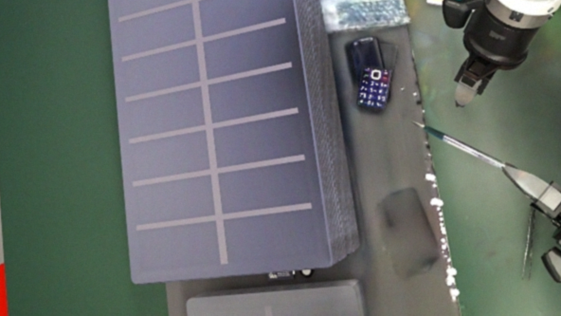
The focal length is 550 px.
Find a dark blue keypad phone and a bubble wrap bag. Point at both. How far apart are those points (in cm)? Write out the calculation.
Dark blue keypad phone: pixel (371, 87), depth ≈ 98.1 cm
Bubble wrap bag: pixel (377, 1), depth ≈ 99.0 cm
Offset across the image ≈ 15.5 cm
Depth offset = 99.0 - 98.1 = 0.9 cm
Distance = sqrt(offset across the image^2 + depth offset^2) = sqrt(15.5^2 + 0.9^2) = 15.5 cm
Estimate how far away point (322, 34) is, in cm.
99.2
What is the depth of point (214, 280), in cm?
105.5
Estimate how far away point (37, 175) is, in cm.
125.6
